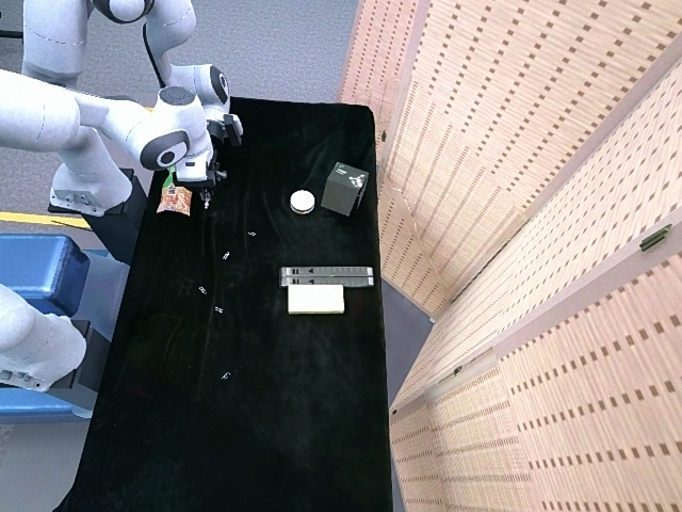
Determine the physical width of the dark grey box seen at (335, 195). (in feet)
Roughly 0.4 feet
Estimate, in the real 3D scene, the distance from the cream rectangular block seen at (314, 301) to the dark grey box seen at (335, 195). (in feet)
Roughly 1.1 feet
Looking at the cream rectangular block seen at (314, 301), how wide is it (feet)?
Roughly 0.3 feet
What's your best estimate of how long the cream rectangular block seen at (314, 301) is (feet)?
Roughly 0.5 feet
